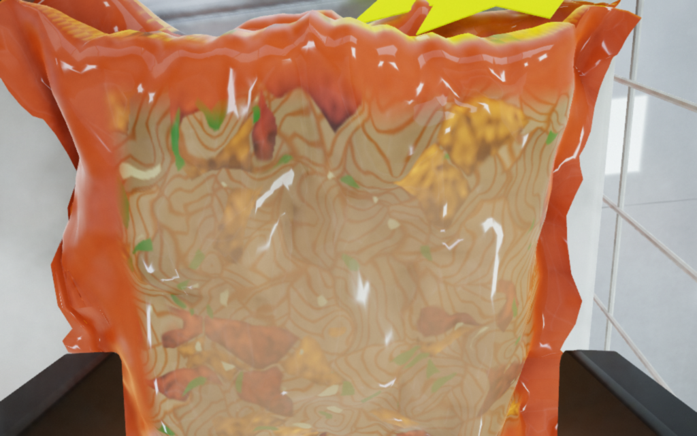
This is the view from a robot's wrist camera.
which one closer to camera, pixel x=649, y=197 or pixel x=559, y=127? pixel x=559, y=127
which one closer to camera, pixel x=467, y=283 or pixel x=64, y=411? pixel x=64, y=411
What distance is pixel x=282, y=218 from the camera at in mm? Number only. 108
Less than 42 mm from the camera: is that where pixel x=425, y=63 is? No
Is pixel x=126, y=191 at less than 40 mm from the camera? No
